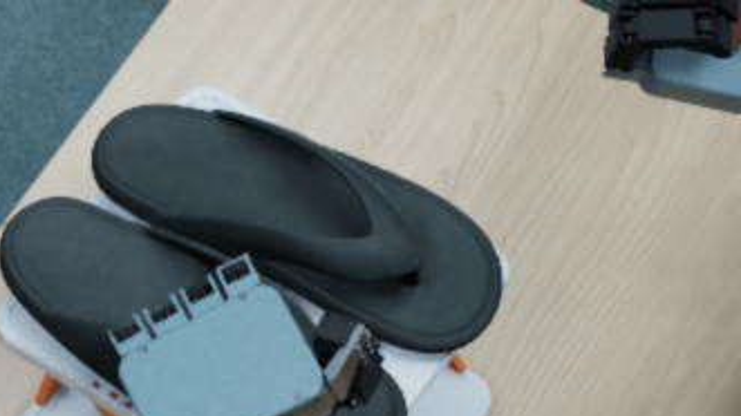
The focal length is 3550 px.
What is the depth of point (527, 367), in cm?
248.0
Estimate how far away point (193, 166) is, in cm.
233.9
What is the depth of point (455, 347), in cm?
226.7
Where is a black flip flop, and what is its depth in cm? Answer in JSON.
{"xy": [305, 195], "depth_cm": 232.8}
